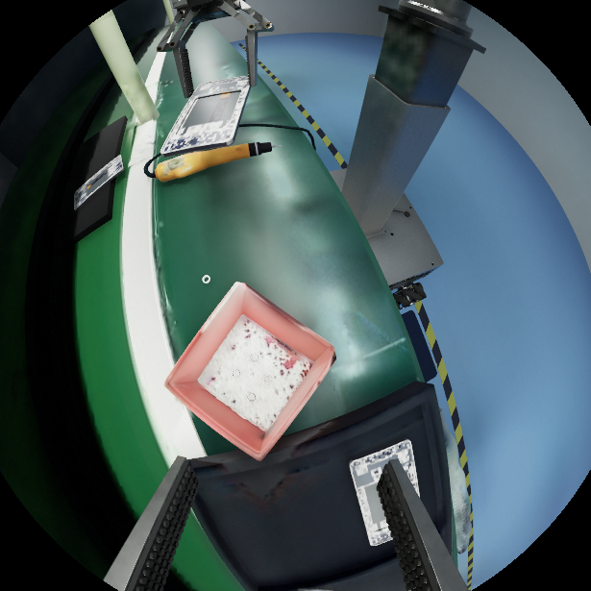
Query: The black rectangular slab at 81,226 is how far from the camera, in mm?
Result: 357 millimeters
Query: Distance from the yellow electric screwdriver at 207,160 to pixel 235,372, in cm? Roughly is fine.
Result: 33 centimeters
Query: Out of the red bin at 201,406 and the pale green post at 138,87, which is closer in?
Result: the red bin
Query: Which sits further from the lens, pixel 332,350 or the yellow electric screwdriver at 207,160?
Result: the yellow electric screwdriver at 207,160
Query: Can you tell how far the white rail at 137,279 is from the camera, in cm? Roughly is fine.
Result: 30 centimeters
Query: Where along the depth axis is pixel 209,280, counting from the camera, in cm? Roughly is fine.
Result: 30 centimeters
